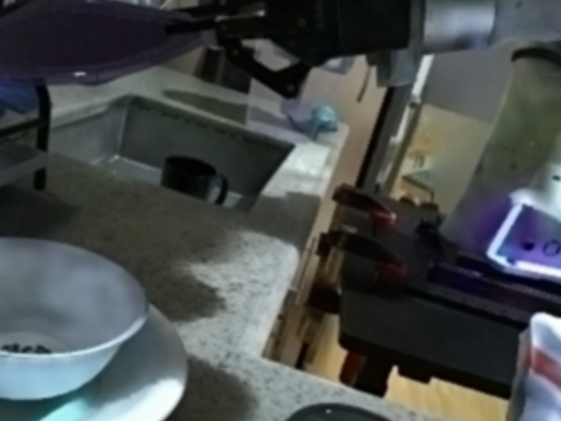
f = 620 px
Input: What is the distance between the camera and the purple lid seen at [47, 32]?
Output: Roughly 418 mm
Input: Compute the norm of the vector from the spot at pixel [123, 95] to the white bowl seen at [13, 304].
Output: Roughly 957 mm
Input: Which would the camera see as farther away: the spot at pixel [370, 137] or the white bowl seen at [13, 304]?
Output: The spot at pixel [370, 137]
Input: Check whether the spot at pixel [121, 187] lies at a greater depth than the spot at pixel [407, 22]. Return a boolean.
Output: True
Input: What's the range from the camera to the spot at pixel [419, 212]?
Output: Roughly 1160 mm
